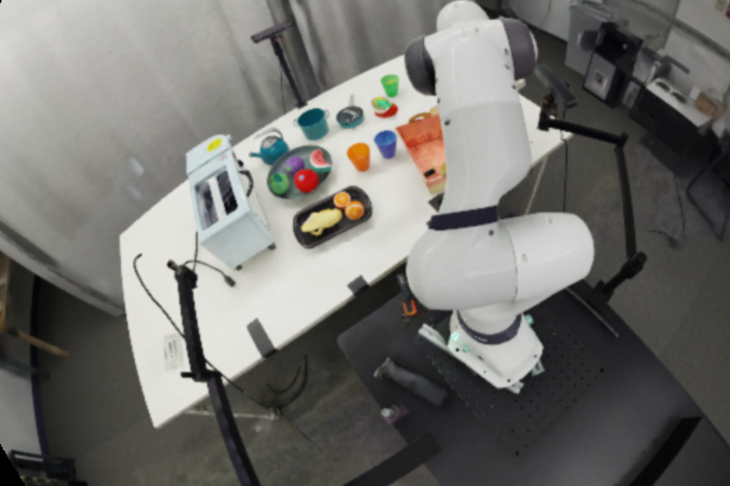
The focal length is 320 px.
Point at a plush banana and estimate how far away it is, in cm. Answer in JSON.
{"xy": [313, 222], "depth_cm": 92.4}
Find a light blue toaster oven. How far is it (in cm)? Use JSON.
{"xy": [221, 215], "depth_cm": 81.3}
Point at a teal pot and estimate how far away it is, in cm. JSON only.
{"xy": [310, 122], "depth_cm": 123.4}
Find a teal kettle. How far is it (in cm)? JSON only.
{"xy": [266, 157], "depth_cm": 112.0}
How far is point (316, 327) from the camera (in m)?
1.597
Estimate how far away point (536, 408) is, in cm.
60.7
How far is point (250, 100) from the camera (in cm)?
159.8
